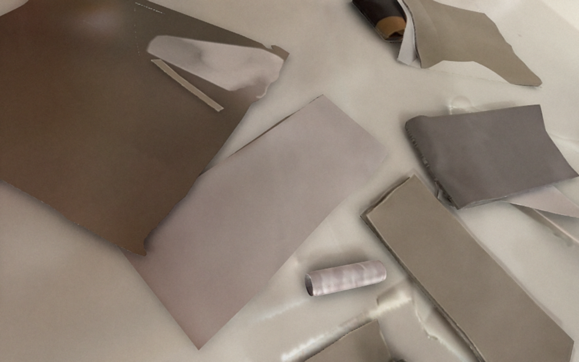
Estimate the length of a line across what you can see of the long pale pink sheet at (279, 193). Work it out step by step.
True size ~ 21.3 cm
Edge pixels: (157, 298), (360, 125)
Size in the image = sqrt((360 - 157)**2 + (298 - 125)**2) = 267 px
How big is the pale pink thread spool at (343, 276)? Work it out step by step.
True size ~ 5.6 cm
Edge pixels: (305, 285), (384, 268)
Size in the image = sqrt((384 - 305)**2 + (285 - 268)**2) = 81 px
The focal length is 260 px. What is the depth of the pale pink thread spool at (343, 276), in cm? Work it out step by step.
Depth = focal length * true size / size in the image = 260 * 5.6 / 81 = 18.0 cm
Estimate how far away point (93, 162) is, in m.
0.17
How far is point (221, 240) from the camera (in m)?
0.17
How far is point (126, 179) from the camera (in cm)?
17.3
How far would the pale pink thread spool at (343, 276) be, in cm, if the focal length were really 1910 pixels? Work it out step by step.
Depth = focal length * true size / size in the image = 1910 * 5.6 / 81 = 132.0 cm
